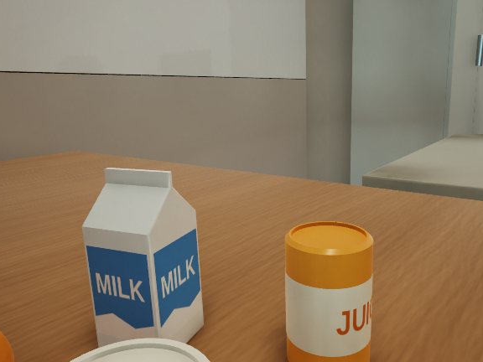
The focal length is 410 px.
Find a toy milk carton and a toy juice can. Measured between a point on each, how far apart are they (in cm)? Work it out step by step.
Toy milk carton: pixel (142, 210), depth ≈ 20.2 cm
Toy juice can: pixel (323, 322), depth ≈ 18.5 cm
Offset in the image plane ≈ 10.0 cm
Depth offset = 20.2 − 18.5 = 1.7 cm
Total distance = √(offset in the image plane² + depth offset²) = √(10.0² + 1.7²) = 10.1 cm
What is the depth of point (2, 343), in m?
0.177
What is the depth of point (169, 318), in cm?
21.1
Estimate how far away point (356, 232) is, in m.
0.204
